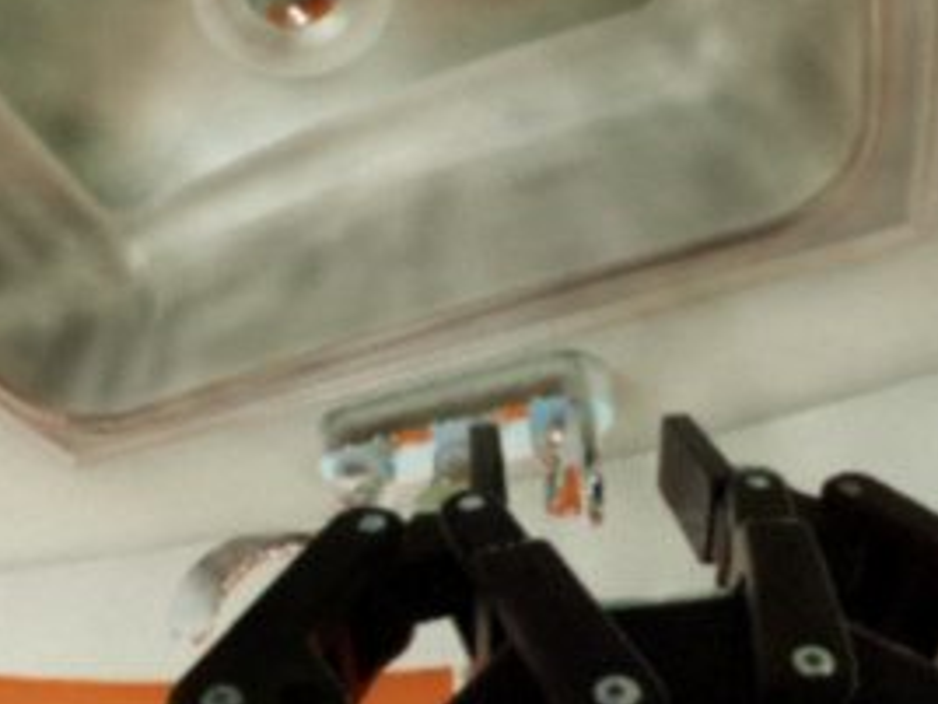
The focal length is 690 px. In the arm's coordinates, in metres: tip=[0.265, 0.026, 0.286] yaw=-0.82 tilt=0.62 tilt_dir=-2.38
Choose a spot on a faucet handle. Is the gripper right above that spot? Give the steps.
Faucet handle: at (565, 492)
Going straight down, the gripper lands at: (501, 45)
Gap right in the image ≈ 0.012 m
Gap up in the image ≈ -0.100 m
Image right, in the arm's axes = (cos(yaw), sin(yaw)) = (cos(-0.82), sin(-0.82)) = (0.682, -0.731)
Image up, in the arm's axes = (-sin(yaw), cos(yaw)) = (0.731, 0.682)
Move = gap right * image right + gap up * image up = 0.012 * (0.682, -0.731) + (-0.100) * (0.731, 0.682) = (-0.065, -0.077) m
Goal = tip + move = (0.265, 0.026) + (-0.065, -0.077) = (0.200, -0.051) m
Distance to move = sqrt((-0.065)^2 + (-0.077)^2) = 0.101 m
Lined up (within 0.02 m)? 0.101 >= 0.02, so no
